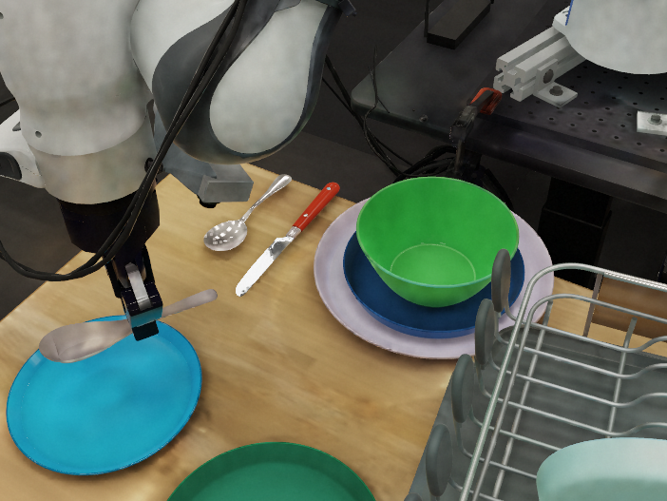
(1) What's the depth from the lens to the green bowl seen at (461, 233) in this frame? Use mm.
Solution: 865 millimeters
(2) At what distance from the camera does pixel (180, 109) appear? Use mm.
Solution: 462 millimeters
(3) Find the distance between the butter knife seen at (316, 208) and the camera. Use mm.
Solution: 925 millimeters
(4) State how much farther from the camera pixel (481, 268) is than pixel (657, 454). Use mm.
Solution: 375 millimeters
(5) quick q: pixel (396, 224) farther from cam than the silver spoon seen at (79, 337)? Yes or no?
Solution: Yes
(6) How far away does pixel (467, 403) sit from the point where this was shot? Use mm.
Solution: 620 millimeters
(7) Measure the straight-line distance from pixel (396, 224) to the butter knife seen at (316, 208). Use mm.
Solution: 108 millimeters
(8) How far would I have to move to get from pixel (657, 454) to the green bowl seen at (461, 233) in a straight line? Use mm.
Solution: 425 millimeters
